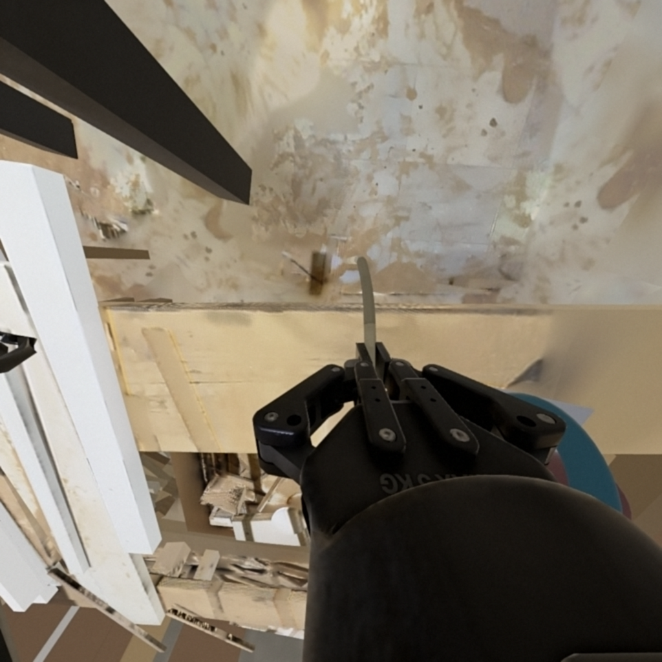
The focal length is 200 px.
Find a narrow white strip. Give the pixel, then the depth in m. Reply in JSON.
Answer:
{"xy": [63, 526], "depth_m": 0.315}

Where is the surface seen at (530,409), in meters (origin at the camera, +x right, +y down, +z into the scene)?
(0.087, 0.034, 0.086)

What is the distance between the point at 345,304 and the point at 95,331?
28.3cm

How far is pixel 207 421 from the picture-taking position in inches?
10.72

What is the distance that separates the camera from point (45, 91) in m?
0.270

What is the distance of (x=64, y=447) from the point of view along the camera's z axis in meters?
0.272

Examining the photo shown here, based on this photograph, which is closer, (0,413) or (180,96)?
(0,413)

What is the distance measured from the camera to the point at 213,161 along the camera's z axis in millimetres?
505

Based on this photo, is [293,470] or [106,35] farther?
[106,35]

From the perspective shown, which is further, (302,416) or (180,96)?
(180,96)

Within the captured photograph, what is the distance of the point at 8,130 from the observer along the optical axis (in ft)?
1.819

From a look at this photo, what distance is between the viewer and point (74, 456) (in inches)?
10.89

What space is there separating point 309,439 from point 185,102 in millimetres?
646

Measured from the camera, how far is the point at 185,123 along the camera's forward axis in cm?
40.3

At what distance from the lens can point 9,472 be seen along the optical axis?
11.63 inches

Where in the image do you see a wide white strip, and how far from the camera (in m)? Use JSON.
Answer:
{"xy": [50, 260], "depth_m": 0.189}

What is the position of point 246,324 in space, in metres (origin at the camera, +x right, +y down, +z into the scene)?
(-0.096, -0.008, 0.225)

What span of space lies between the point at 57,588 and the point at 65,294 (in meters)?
0.700

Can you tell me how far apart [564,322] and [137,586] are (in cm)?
83.7
